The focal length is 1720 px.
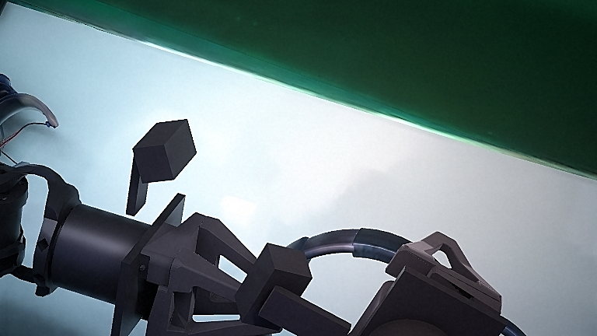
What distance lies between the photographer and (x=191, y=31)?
4.807ft

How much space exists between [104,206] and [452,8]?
1.128 ft

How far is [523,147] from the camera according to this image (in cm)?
140.3

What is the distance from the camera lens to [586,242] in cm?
135.5

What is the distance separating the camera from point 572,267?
4.413ft

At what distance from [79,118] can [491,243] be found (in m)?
0.35

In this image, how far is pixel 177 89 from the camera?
1.43 metres

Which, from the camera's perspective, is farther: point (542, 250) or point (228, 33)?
point (228, 33)

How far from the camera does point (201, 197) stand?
1.38 metres

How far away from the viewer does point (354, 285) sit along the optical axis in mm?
1343

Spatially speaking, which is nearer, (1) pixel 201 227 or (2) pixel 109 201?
(1) pixel 201 227

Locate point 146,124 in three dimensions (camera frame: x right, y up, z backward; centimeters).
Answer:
(-12.5, 3.6, -141.7)

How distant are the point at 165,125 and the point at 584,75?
0.47m

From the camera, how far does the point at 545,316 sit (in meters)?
1.33

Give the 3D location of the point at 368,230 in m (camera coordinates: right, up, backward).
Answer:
(0.044, -0.039, -1.074)

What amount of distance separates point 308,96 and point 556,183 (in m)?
0.22

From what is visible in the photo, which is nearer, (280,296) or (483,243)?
(280,296)

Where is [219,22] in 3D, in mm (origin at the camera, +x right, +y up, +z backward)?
(-67, 124, -1469)

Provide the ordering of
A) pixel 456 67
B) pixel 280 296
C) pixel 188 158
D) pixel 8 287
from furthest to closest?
pixel 456 67, pixel 8 287, pixel 188 158, pixel 280 296

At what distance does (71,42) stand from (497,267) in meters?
0.41

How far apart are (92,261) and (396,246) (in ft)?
0.65

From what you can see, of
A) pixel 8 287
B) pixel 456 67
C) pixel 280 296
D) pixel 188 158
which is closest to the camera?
pixel 280 296

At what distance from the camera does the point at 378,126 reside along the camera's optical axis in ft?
4.63
